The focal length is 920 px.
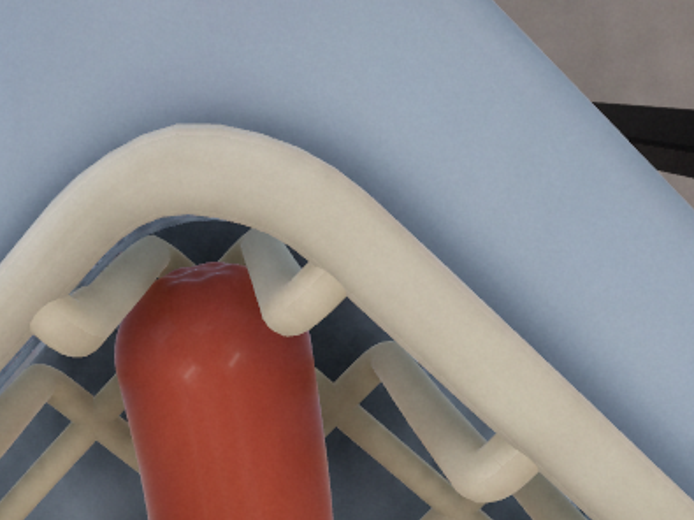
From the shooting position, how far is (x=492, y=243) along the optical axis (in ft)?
0.303

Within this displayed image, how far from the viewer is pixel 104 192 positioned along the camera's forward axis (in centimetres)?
7.7

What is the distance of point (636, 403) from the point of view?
0.321 ft

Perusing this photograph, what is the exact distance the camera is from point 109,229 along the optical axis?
79 millimetres

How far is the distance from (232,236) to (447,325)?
0.065m

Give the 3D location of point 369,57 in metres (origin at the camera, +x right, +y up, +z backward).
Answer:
(0.002, 0.018, -0.087)

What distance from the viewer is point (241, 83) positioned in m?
0.086

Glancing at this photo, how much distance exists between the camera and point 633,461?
8.9 centimetres

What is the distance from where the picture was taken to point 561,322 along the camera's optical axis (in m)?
0.095

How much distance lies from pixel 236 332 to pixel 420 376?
0.026m

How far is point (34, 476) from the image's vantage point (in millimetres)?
136

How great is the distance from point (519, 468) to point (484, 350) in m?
0.013

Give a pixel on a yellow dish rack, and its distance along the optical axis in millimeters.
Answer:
(246, 178), 79 millimeters

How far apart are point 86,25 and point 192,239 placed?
62mm

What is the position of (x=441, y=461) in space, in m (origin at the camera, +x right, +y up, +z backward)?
(0.010, -0.021, -0.097)
